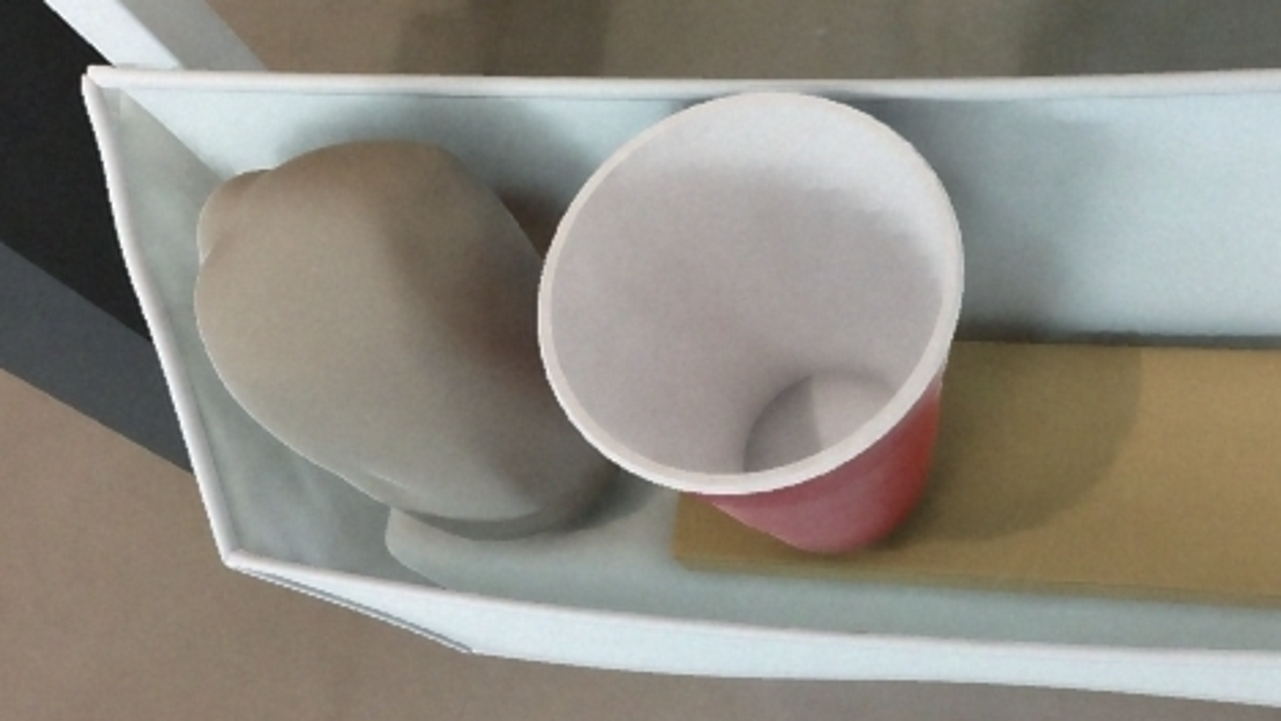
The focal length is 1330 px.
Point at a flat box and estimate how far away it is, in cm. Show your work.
Position in the image: (1208, 520)
Endpoints: (982, 589), (998, 344)
Size in pixels = sqrt((998 - 982)^2 + (589 - 344)^2) = 246 px
Real size ≈ 7.3 cm
Depth = focal length * real size / size in pixels = 1330 * 7.3 / 246 = 39.5 cm
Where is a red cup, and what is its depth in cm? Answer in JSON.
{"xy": [831, 263], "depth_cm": 34.9}
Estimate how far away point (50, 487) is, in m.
1.077
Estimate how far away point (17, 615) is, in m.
1.042
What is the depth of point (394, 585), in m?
0.382
